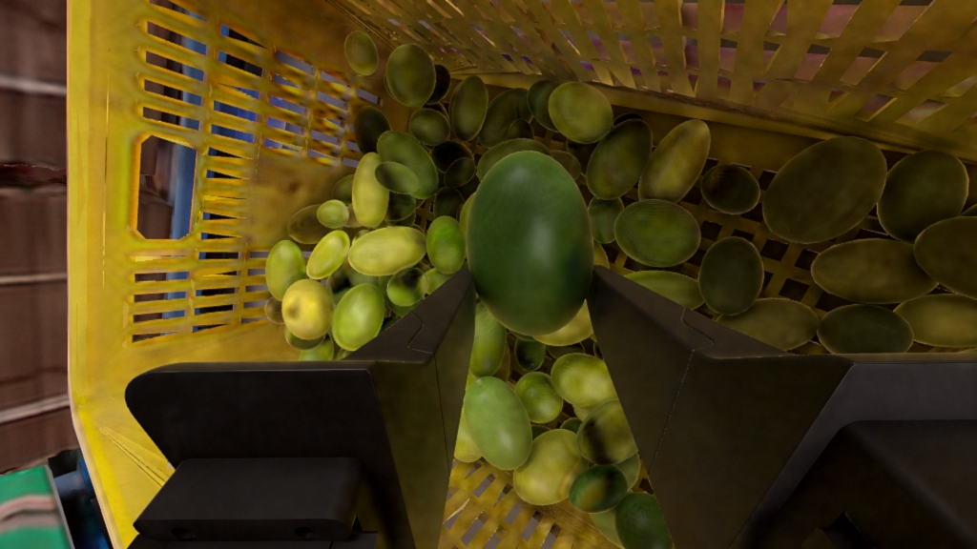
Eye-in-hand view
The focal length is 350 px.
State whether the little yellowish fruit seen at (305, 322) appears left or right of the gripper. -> left
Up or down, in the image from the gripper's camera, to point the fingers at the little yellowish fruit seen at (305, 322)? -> down
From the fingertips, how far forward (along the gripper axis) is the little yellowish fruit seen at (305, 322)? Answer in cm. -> 11.5
